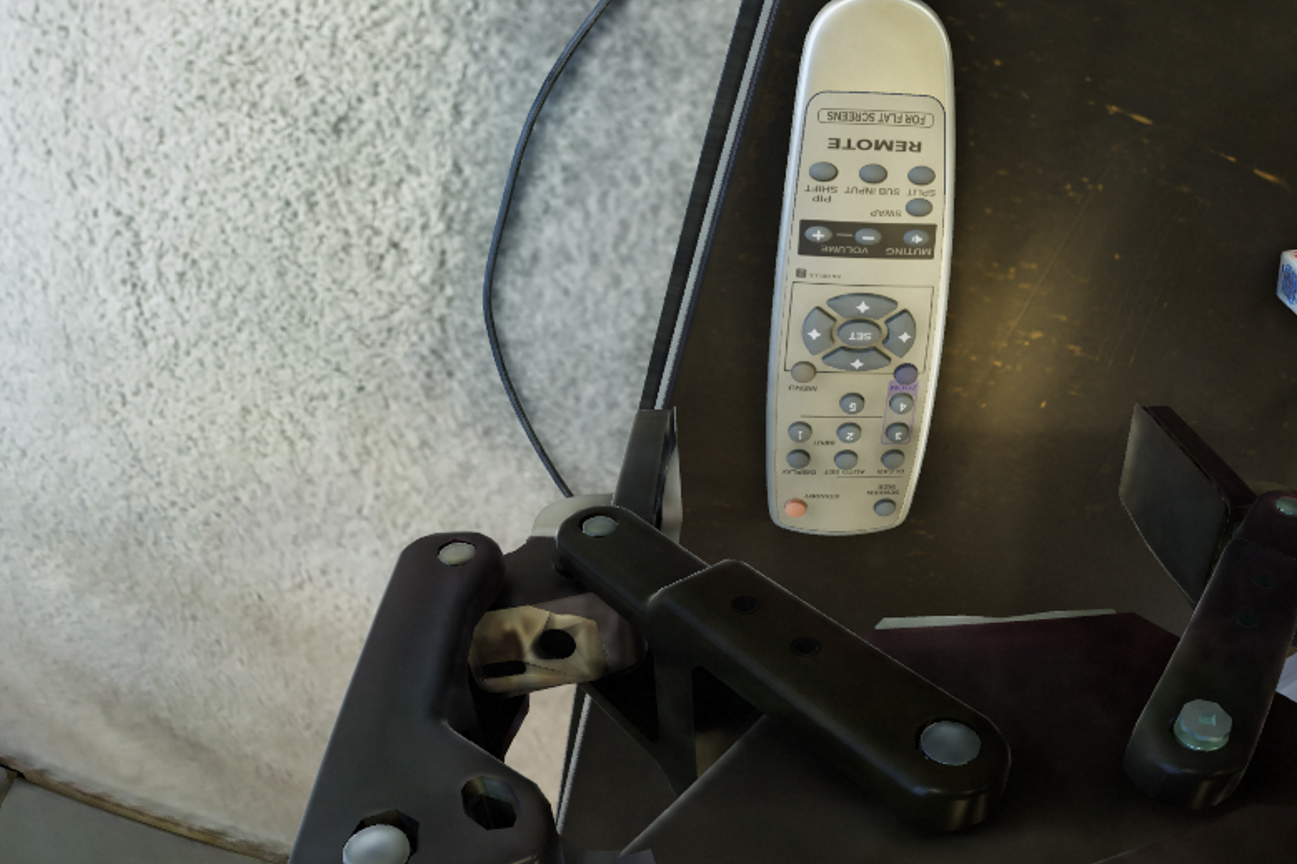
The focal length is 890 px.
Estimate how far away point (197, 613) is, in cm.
90.3
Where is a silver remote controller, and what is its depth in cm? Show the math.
Pixel: (839, 215)
Edges: (777, 254), (950, 270)
Apparent size = √((950 − 777)² + (270 − 254)²) = 174 px
Physical size ≈ 4.5 cm
Depth = focal length × physical size / apparent size = 890 × 4.5 / 174 = 23.0 cm
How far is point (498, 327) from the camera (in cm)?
70.0
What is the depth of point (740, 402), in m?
0.269
